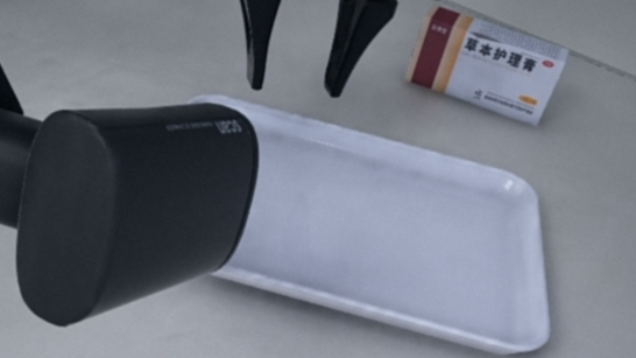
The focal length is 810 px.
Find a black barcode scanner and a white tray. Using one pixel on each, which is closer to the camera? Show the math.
Black barcode scanner: pixel (176, 213), depth ≈ 28.4 cm
White tray: pixel (408, 264), depth ≈ 51.0 cm
Comparison: 28.4 < 51.0
Answer: black barcode scanner
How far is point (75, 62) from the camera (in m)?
0.636
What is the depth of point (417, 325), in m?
0.452
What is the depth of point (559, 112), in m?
0.724
